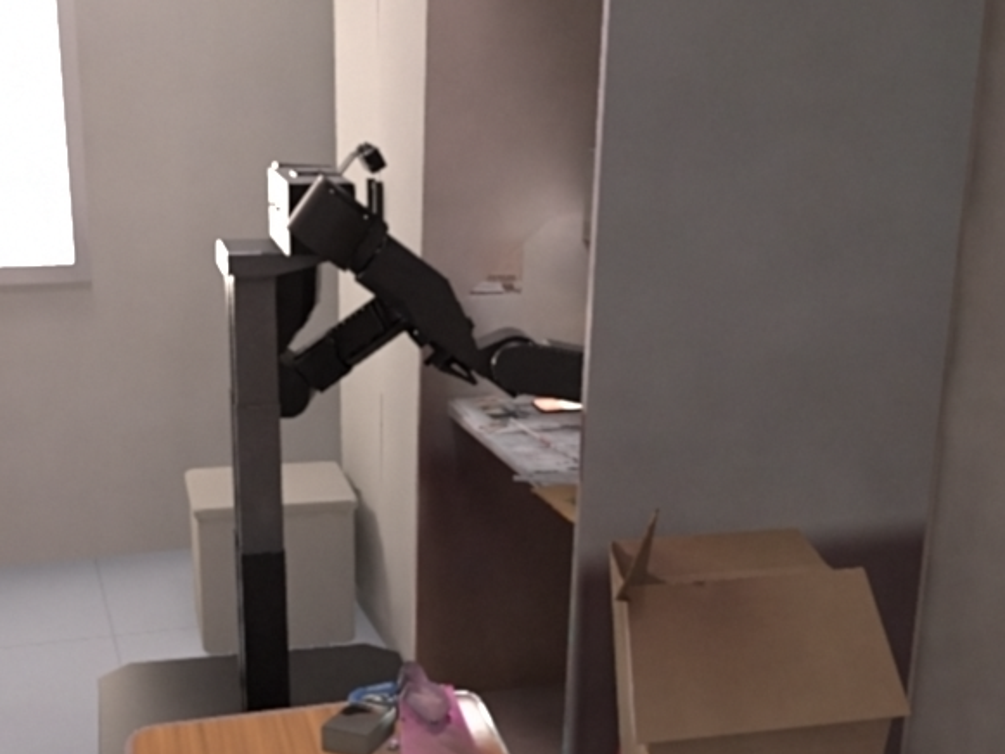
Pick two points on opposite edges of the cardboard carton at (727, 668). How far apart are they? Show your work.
Actual size ≈ 36.7 cm
Opposite edges: (617, 675), (894, 660)
Size in the image = √((894 - 617)² + (675 - 660)²) = 277 px
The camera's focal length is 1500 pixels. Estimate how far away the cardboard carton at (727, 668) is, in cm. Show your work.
Depth = focal length · actual size / size in the image = 1500 · 36.7 / 277 = 198.7 cm
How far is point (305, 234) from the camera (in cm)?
231.7
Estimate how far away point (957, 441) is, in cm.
236.2
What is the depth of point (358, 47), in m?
3.419
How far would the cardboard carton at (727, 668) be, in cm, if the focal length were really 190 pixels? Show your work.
Depth = focal length · actual size / size in the image = 190 · 36.7 / 277 = 25.2 cm
